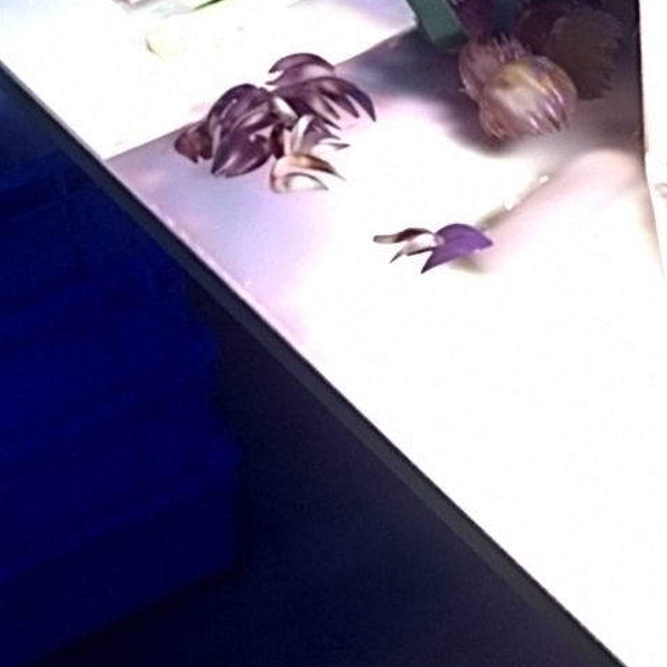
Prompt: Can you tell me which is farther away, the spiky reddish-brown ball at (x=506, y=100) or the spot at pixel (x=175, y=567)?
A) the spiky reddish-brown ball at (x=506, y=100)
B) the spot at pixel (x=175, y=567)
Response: B

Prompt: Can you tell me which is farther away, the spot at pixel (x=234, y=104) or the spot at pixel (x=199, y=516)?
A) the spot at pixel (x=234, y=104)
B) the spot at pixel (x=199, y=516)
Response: B

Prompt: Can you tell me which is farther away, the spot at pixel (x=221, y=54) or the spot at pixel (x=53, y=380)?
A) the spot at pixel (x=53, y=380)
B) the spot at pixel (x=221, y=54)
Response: A

